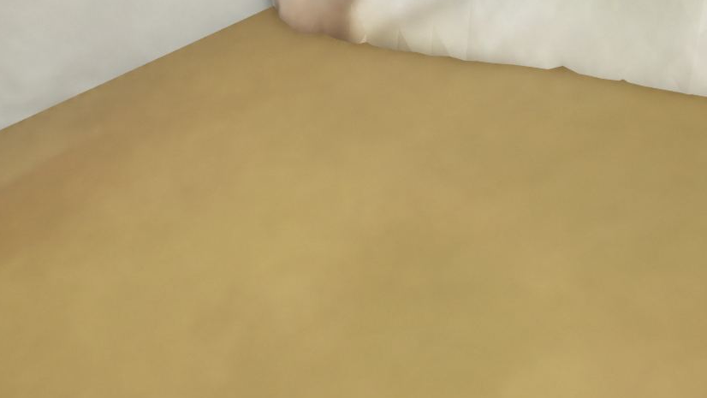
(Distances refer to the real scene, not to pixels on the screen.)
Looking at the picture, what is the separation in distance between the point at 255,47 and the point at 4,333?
10.0cm

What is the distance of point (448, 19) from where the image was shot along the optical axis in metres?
0.197

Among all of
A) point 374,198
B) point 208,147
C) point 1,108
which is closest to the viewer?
point 374,198

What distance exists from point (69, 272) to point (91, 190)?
0.085ft

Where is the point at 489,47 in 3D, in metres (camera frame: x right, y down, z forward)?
(0.034, -0.038, 0.194)

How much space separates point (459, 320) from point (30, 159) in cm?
12.7

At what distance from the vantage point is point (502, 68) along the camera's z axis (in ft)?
0.628

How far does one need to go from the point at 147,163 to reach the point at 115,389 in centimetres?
6.4

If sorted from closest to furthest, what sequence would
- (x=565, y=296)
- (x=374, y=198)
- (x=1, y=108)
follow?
(x=565, y=296) → (x=374, y=198) → (x=1, y=108)

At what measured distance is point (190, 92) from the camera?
0.214 m

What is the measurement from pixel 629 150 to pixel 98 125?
0.138 meters

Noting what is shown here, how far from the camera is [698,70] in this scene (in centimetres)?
17.0

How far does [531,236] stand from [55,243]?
111 mm

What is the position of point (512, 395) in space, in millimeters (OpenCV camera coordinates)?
(29, 36, 136)

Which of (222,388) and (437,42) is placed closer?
(222,388)

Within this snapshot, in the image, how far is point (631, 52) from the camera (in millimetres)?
178

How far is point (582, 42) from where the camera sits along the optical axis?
0.183 meters

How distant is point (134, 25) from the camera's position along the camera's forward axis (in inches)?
8.73

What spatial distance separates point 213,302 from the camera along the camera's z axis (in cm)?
16.3

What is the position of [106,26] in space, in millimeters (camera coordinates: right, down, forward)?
(-67, -47, 219)

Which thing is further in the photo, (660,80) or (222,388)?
(660,80)

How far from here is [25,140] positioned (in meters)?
0.217
